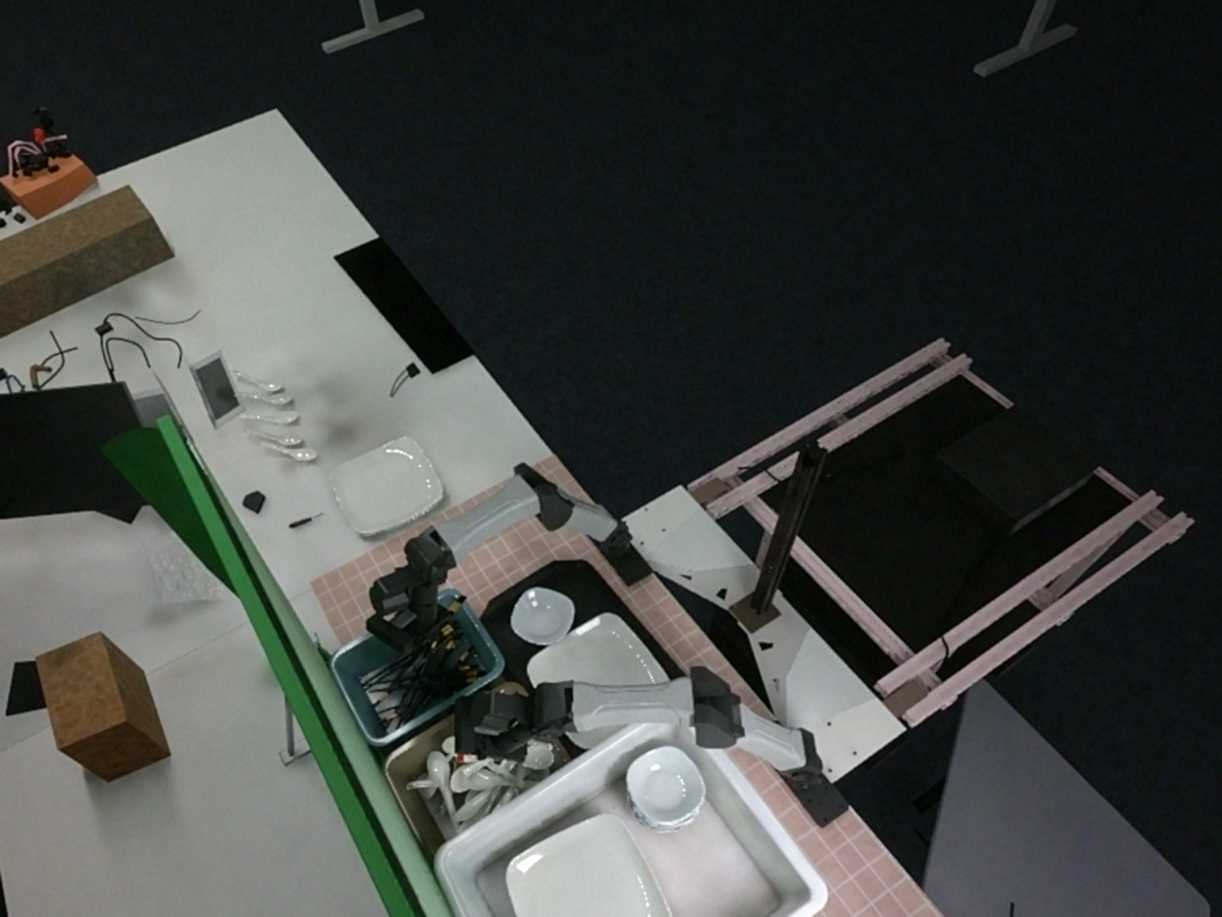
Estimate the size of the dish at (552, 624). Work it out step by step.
Real span ≈ 12.7 cm
Edge pixels: (515, 607), (570, 626)
Apparent span = √((570 − 515)² + (626 − 607)²) = 58 px
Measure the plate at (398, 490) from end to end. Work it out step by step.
Real span ≈ 24.1 cm
Edge pixels: (340, 507), (432, 466)
Apparent span = √((432 − 340)² + (507 − 466)²) = 101 px
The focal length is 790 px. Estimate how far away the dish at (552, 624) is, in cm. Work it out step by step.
Depth = focal length × real span / apparent span = 790 × 12.7 / 58 = 173.0 cm
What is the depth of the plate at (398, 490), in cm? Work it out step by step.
Depth = focal length × real span / apparent span = 790 × 24.1 / 101 = 188.5 cm
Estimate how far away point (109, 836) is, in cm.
154.0
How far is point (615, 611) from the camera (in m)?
1.709
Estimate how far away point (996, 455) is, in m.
1.822
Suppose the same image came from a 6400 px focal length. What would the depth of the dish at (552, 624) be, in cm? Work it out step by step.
Depth = focal length × real span / apparent span = 6400 × 12.7 / 58 = 1401.4 cm
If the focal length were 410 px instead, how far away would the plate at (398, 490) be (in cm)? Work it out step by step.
Depth = focal length × real span / apparent span = 410 × 24.1 / 101 = 97.8 cm
